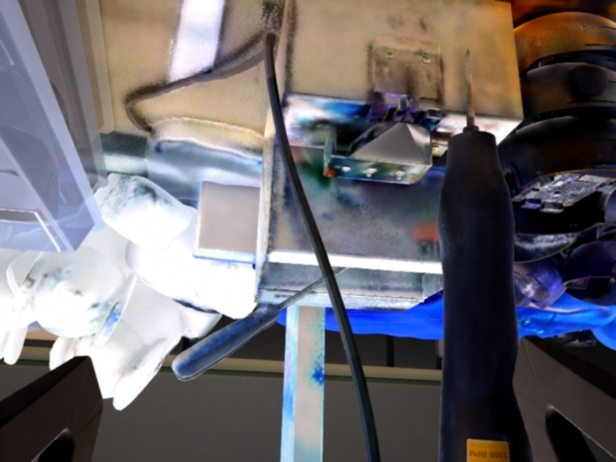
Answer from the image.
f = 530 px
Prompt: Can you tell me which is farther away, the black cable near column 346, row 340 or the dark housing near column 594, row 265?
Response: dark housing

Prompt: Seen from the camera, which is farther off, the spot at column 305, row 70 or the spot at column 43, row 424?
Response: spot at column 305, row 70

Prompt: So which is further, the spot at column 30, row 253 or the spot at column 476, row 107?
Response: spot at column 30, row 253

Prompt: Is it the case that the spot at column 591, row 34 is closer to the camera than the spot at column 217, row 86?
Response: Yes.

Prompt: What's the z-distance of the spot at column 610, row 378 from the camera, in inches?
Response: 3.4

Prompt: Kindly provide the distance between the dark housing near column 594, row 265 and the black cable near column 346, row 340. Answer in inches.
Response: 16.8

